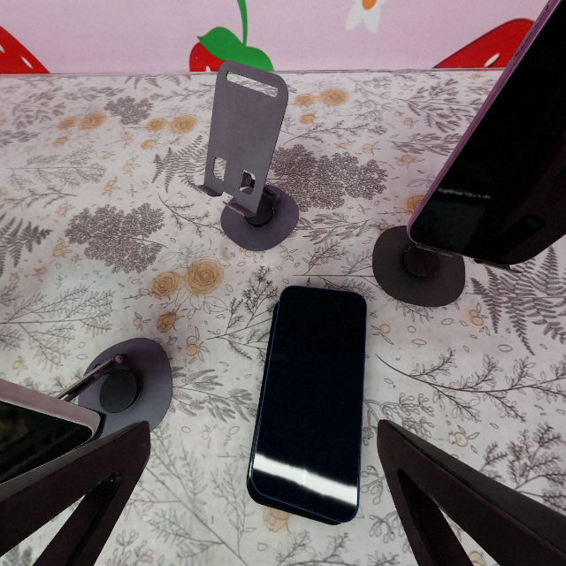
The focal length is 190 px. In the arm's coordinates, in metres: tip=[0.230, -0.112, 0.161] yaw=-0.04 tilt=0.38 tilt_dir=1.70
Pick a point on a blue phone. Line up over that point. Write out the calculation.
Blue phone: pixel (317, 465)
Spot straight below the gripper: (280, 392)
Offset right in the picture ≈ 0.025 m
Offset up in the picture ≈ -0.042 m
Picture right, in the arm's axes = (cos(yaw), sin(yaw)) = (cos(-0.04), sin(-0.04)) = (0.999, -0.040)
Picture up, in the arm's axes = (-sin(yaw), cos(yaw)) = (0.040, 0.999)
Move = offset right × picture right + offset up × picture up = 0.025 × (0.999, -0.040) + (-0.042) × (0.040, 0.999) = (0.023, -0.043) m
Goal = tip + move = (0.230, -0.112) + (0.023, -0.043) = (0.253, -0.155) m
Length of the move = √(0.023² + (-0.043)²) = 0.049 m
Already lined up (within 0.02 m)? 0.049 ≥ 0.02, so no
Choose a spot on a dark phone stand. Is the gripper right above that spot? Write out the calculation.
Dark phone stand: pixel (431, 279)
Spot straight below the gripper: (280, 392)
Offset right in the picture ≈ 0.139 m
Offset up in the picture ≈ 0.091 m
Picture right, in the arm's axes = (cos(yaw), sin(yaw)) = (cos(-0.04), sin(-0.04)) = (0.999, -0.040)
Picture up, in the arm's axes = (-sin(yaw), cos(yaw)) = (0.040, 0.999)
Move = offset right × picture right + offset up × picture up = 0.139 × (0.999, -0.040) + 0.091 × (0.040, 0.999) = (0.143, 0.085) m
Goal = tip + move = (0.230, -0.112) + (0.143, 0.085) = (0.373, -0.027) m
Length of the move = √(0.143² + 0.085²) = 0.166 m
Lined up (within 0.02 m)? 0.166 ≥ 0.02, so no
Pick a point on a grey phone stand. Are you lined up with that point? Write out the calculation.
Grey phone stand: pixel (245, 136)
Spot straight below the gripper: (280, 392)
Offset right in the picture ≈ -0.019 m
Offset up in the picture ≈ 0.172 m
Picture right, in the arm's axes = (cos(yaw), sin(yaw)) = (cos(-0.04), sin(-0.04)) = (0.999, -0.040)
Picture up, in the arm's axes = (-sin(yaw), cos(yaw)) = (0.040, 0.999)
Move = offset right × picture right + offset up × picture up = -0.019 × (0.999, -0.040) + 0.172 × (0.040, 0.999) = (-0.012, 0.173) m
Goal = tip + move = (0.230, -0.112) + (-0.012, 0.173) = (0.218, 0.061) m
Length of the move = √((-0.012)² + 0.173²) = 0.173 m
Lined up (within 0.02 m)? 0.173 ≥ 0.02, so no
